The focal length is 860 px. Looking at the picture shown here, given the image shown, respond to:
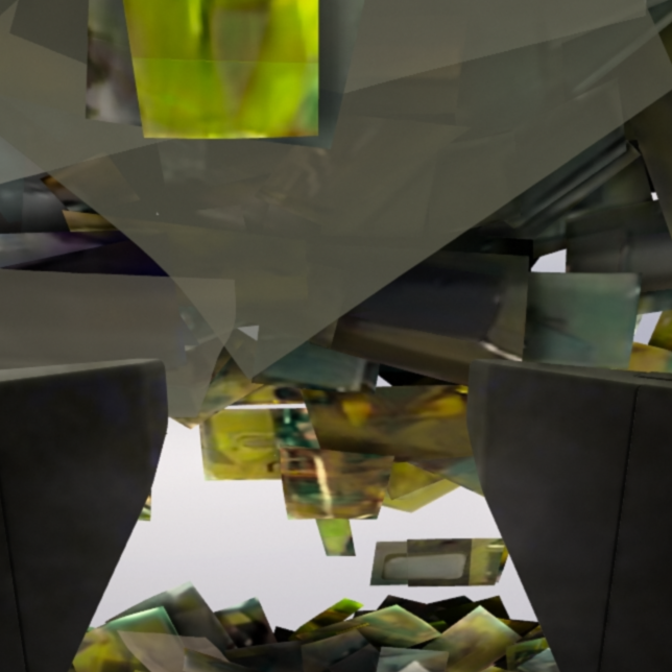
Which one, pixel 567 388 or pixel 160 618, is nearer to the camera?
pixel 567 388

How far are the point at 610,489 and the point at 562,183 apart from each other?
99mm

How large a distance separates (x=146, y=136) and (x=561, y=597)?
0.08 meters

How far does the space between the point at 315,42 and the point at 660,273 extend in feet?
0.33

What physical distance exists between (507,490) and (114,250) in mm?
88

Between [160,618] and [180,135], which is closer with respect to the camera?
[180,135]

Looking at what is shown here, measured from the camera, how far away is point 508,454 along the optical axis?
0.10m

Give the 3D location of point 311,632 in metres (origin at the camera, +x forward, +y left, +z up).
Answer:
(0.281, 0.008, -0.096)

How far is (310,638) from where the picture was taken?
28.3 centimetres

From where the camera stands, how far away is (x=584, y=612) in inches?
3.29

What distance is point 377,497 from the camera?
0.23 m

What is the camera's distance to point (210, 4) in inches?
4.44

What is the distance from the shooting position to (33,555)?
0.08 metres

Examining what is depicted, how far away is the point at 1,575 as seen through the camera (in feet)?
0.25

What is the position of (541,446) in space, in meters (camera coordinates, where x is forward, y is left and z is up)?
(0.093, -0.022, -0.012)

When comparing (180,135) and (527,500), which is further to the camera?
(180,135)

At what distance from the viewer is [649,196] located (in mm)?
172
